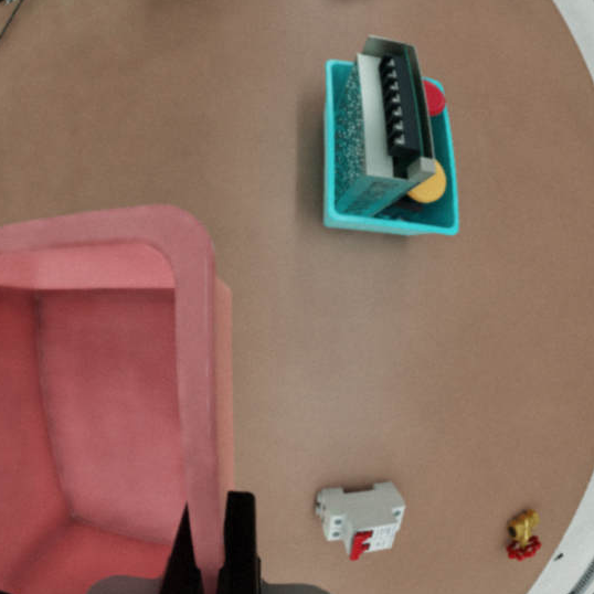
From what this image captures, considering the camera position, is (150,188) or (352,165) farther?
(150,188)

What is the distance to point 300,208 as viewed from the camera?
295 mm

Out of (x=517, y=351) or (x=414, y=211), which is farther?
(x=517, y=351)

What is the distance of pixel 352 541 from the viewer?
0.773ft

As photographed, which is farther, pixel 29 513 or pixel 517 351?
pixel 517 351

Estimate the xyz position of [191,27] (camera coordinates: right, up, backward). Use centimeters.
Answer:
(-11.3, 32.9, -27.6)

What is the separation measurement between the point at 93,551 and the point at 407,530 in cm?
37.5

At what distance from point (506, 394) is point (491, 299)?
12.0cm

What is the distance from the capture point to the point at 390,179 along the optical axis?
0.188m

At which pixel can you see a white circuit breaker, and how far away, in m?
(367,523), 0.243 m

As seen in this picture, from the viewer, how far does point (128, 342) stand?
0.352 ft

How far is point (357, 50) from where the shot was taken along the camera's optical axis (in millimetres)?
296

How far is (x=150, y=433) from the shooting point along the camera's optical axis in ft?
0.357

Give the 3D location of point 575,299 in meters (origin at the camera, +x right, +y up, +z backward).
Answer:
(0.395, -0.004, -0.334)

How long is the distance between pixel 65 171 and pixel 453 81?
474 mm

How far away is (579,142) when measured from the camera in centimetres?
33.3

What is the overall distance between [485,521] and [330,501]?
277 mm

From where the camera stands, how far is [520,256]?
12.64 inches
